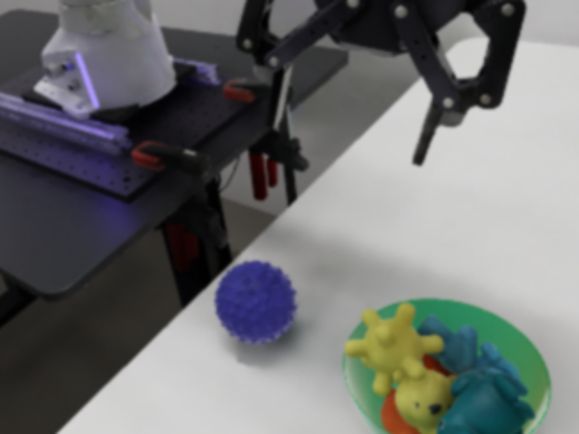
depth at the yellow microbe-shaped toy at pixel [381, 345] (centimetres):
52.6
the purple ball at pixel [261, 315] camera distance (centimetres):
61.3
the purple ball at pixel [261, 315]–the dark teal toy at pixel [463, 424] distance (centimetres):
20.6
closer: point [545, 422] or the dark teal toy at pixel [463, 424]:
dark teal toy at pixel [463, 424]
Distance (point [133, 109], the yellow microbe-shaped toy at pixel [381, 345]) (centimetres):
45.7
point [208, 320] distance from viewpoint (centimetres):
69.6
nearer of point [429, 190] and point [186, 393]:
point [186, 393]
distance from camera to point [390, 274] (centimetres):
73.4
